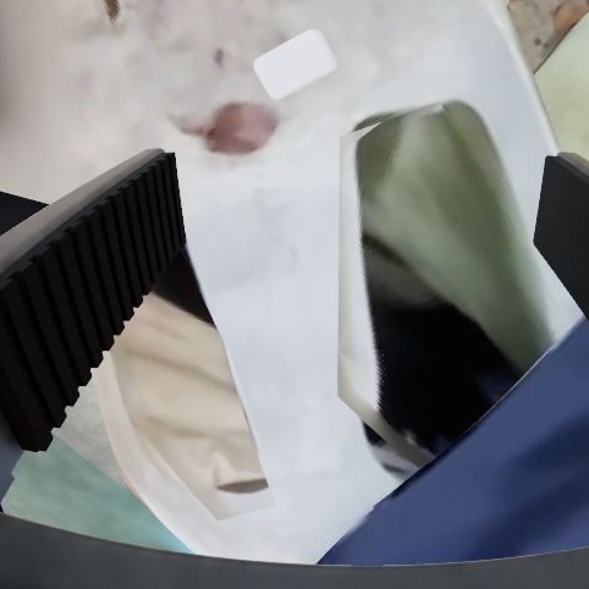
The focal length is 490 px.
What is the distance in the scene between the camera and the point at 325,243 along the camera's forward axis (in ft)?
0.849

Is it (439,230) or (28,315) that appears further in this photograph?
(439,230)

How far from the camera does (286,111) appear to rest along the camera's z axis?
262 millimetres

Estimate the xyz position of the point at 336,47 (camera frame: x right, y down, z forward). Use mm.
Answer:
(20, -134, 239)

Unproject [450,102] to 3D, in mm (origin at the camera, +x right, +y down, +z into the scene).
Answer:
(80, -102, 233)

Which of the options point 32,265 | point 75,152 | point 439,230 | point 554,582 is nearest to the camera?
point 554,582

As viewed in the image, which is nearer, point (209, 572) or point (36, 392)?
point (209, 572)

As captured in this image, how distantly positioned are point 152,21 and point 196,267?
0.485 ft

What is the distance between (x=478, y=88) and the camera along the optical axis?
0.227m

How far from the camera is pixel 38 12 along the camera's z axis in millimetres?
246

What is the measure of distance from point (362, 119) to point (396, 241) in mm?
71

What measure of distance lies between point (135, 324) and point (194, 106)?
0.499 ft

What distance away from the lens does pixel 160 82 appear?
26.2cm

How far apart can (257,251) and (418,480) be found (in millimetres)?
149

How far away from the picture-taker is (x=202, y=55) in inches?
9.90

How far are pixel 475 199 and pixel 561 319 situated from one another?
9.3 centimetres

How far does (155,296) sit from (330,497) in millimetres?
170

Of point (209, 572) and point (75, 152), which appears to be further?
point (75, 152)

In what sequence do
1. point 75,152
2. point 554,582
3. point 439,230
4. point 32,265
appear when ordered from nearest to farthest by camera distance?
point 554,582 < point 32,265 < point 439,230 < point 75,152

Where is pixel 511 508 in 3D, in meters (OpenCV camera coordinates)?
(0.084, 0.087, 0.167)

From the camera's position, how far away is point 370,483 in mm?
248

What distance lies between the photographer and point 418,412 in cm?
29.0

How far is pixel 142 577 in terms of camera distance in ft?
0.063
